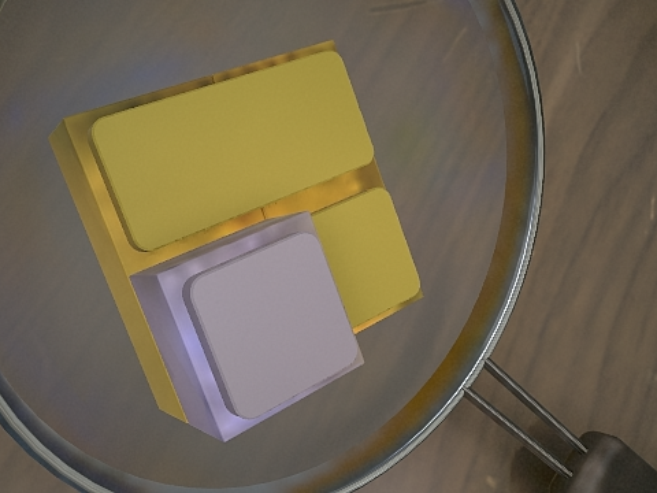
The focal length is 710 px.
Q: I'd like the distance from the camera to the spot at (210, 349). Round it. Tell me briefly.
A: 12 cm.
Q: camera-to-spot at (288, 207) minus camera-to-pale lavender block @ (232, 371)? Round it. Tell me briefly.
A: 3 cm behind.
Q: How far does the yellow block @ (234, 149) lie from the point of view of this shot? Round it. Tell me briefly.
A: It's roughly 14 cm from the lens.
Q: How far is the pale lavender block @ (232, 371) away from the yellow block @ (234, 149)? Round it. Tell me briefly.
A: Around 5 cm.
Q: Checking: how far is the spot at (530, 407) from my camera right now? Round it. Tell me briefly.
A: 17 cm or so.
Q: Work out whether the spot at (379, 243) or the spot at (531, 295) is the more distant one. Tell me briefly.
A: It would be the spot at (531, 295).
Q: Could you tell me how far apart the spot at (288, 207) and the spot at (530, 407) really are? Round it. Tell me briefly.
A: Straight line: 7 cm.
Q: Is the spot at (639, 143) in excess of 60 cm from the lens? Yes or no?
A: No.
